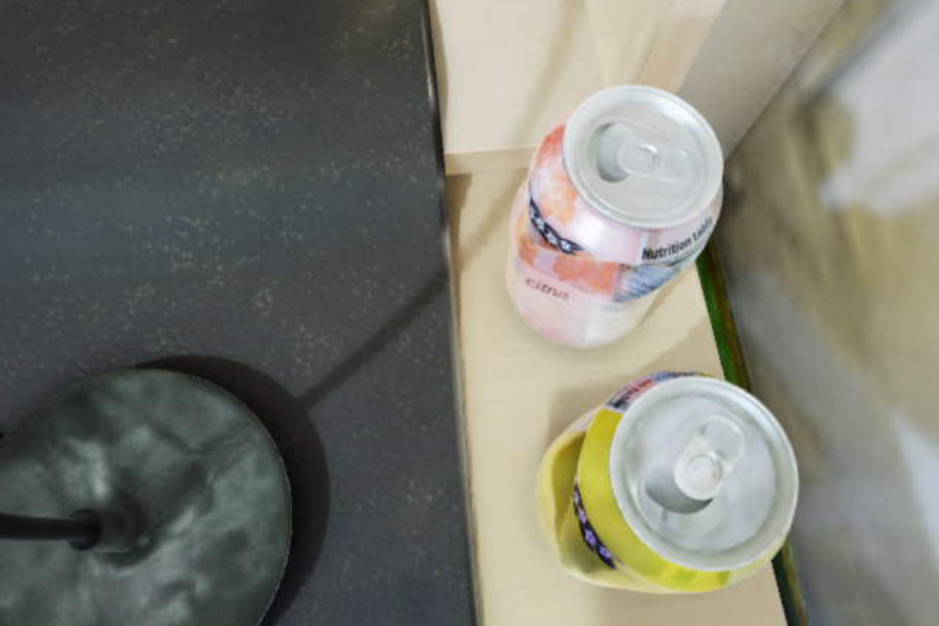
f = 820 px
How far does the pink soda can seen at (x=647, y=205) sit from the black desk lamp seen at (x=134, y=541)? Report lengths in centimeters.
22.0 centimeters.
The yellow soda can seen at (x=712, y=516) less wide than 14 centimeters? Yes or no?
Yes.
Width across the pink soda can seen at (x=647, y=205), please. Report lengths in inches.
2.7 inches.
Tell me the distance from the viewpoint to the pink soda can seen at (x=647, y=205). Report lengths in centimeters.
26.7 centimeters.
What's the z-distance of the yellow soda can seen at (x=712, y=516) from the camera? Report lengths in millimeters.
301 millimeters.
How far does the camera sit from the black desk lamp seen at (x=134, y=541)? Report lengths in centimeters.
30.0 centimeters.
